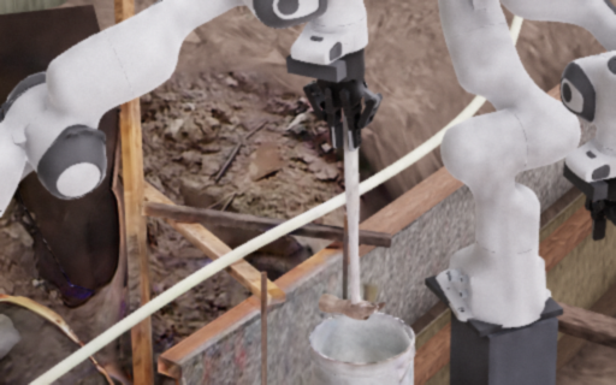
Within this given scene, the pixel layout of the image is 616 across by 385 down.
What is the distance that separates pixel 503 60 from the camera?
3805 millimetres

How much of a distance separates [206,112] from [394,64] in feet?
1.73

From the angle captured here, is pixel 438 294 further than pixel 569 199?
No

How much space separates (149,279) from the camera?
464.9cm

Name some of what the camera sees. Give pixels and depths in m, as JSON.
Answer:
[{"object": "wooden batten", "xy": [243, 220], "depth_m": 4.444}, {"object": "white hose", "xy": [163, 301], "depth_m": 4.197}]

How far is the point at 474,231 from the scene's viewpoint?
193.07 inches

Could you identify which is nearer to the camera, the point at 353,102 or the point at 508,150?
the point at 353,102

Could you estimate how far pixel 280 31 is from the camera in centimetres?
505.1

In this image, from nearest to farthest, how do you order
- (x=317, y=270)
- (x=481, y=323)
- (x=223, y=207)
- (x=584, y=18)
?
(x=584, y=18)
(x=481, y=323)
(x=317, y=270)
(x=223, y=207)

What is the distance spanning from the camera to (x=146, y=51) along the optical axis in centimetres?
324.6

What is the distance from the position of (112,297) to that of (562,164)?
1.23m

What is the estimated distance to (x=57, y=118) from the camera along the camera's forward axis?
129.12 inches

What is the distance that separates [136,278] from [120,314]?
6.02 inches

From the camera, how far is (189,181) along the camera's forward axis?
15.471 feet

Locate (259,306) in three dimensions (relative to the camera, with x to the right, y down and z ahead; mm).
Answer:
(-92, 215, 4225)

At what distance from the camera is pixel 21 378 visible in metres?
4.30

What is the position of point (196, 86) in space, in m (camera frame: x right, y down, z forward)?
(-0.241, -0.230, 4.839)

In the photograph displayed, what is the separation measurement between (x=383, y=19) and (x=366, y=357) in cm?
162.5
